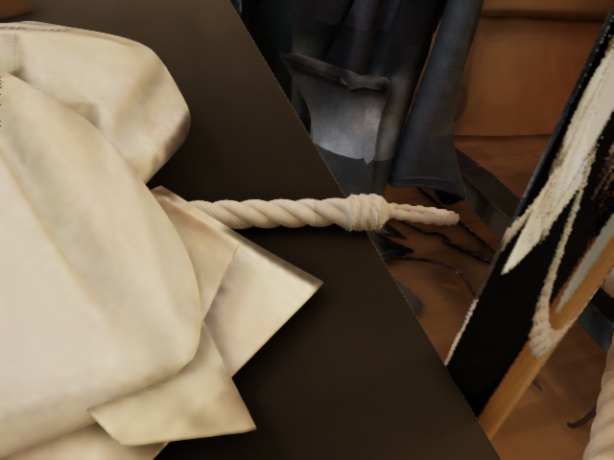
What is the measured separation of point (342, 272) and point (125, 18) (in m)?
0.333

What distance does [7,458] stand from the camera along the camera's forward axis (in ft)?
0.342

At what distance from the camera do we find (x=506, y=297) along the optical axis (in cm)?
11.9

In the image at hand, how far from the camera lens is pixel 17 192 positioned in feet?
0.436

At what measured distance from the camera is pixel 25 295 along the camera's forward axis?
11.3 cm

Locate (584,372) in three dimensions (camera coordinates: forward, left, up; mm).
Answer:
(713, -426, -219)

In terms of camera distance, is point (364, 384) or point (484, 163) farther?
point (484, 163)

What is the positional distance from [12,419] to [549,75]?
1385 mm

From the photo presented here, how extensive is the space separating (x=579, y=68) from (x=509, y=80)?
0.665 ft

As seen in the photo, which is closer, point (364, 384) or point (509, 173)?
point (364, 384)

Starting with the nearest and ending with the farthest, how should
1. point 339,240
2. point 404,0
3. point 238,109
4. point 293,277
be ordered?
point 293,277
point 339,240
point 238,109
point 404,0

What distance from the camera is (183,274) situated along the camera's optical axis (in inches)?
5.22

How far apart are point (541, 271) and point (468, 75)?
1.178 m

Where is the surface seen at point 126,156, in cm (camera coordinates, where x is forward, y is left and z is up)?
(17.2, 6.7, 2.7)

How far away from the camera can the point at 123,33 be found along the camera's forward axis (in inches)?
14.36

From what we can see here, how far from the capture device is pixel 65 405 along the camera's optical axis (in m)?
0.102

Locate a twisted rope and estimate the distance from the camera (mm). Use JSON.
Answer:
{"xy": [243, 213], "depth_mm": 186}

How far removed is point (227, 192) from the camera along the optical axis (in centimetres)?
21.4
